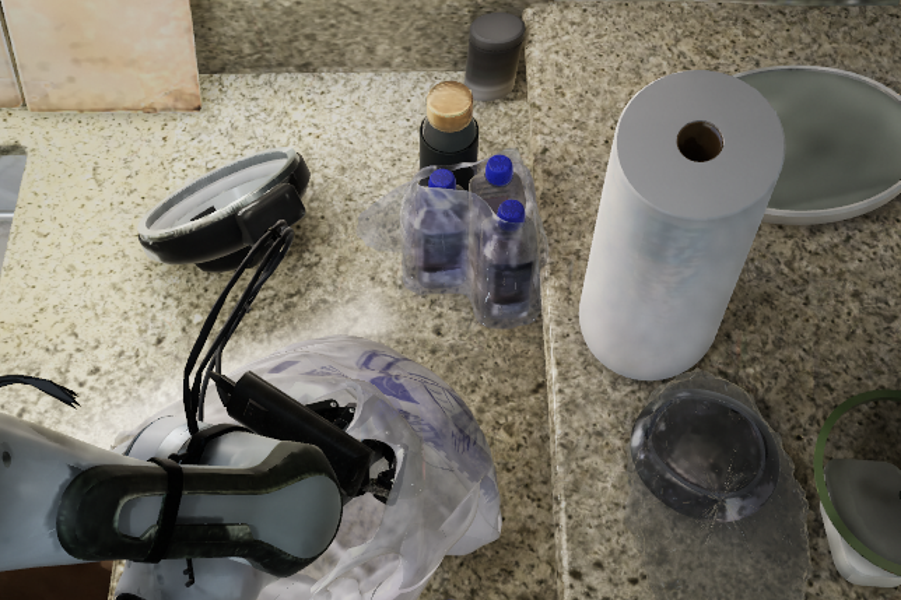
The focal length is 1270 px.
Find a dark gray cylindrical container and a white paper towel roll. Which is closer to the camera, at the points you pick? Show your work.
Dark gray cylindrical container: at (495, 79), depth ≈ 166.6 cm
White paper towel roll: at (638, 312), depth ≈ 123.1 cm
Depths: 123.1 < 166.6
Answer: white paper towel roll
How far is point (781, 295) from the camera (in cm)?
138.8
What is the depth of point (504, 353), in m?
1.496
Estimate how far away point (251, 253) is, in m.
1.047
